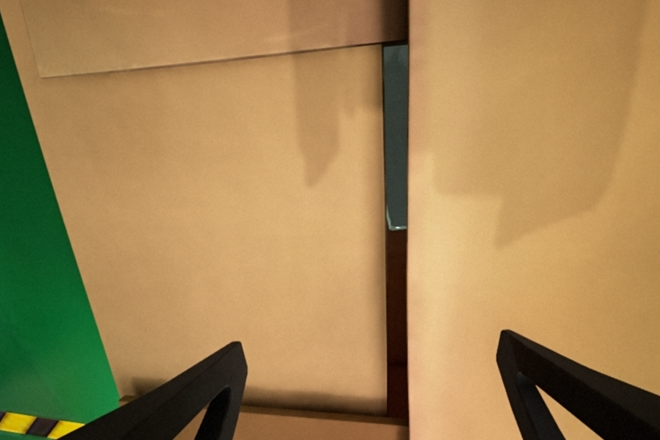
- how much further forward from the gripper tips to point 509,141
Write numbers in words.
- Two inches
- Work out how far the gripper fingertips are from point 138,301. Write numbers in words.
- Six inches
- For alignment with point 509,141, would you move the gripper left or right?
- Right
